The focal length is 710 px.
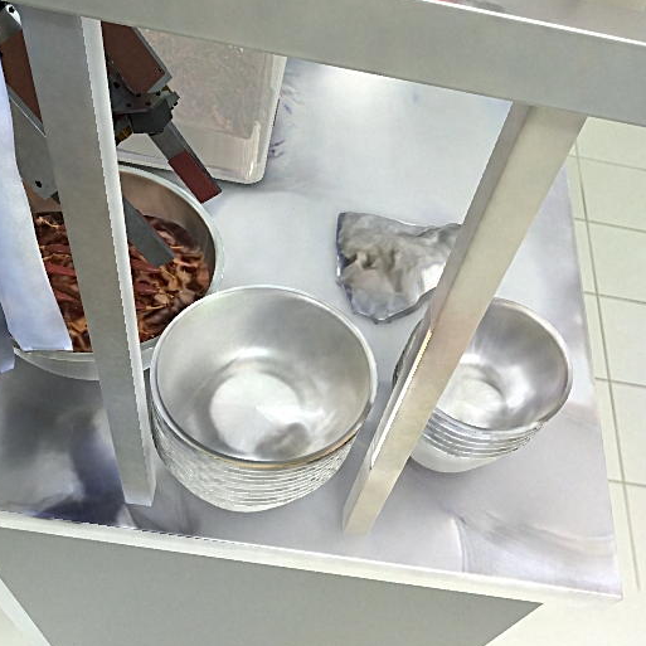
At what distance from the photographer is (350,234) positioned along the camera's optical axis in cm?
84.0

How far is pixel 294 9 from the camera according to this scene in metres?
0.250

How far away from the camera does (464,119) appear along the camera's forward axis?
102.9 cm

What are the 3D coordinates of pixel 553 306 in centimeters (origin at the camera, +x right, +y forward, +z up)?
(26.7, 83.2, 1.6)

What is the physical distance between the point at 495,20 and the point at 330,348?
371 millimetres

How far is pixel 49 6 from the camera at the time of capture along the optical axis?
25.8 centimetres

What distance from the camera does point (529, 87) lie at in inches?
10.32

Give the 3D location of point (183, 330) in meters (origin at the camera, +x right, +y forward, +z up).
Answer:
(-0.110, 0.563, -0.008)

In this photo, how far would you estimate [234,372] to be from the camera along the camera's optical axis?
60.1cm

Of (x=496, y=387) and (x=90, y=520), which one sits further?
(x=496, y=387)

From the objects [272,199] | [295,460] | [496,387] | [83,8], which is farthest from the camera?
[272,199]

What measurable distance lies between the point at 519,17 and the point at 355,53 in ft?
0.177

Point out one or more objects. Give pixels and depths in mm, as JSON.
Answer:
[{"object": "empty metal bowl", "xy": [266, 398], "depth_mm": 587}, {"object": "gray cloth", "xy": [412, 253], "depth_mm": 799}]

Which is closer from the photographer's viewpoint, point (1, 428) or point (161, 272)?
point (1, 428)

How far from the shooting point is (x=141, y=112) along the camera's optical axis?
52.3 centimetres

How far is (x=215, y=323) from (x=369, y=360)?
0.133 m

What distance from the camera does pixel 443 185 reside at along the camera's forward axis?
93.5cm

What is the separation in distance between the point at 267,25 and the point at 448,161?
2.434ft
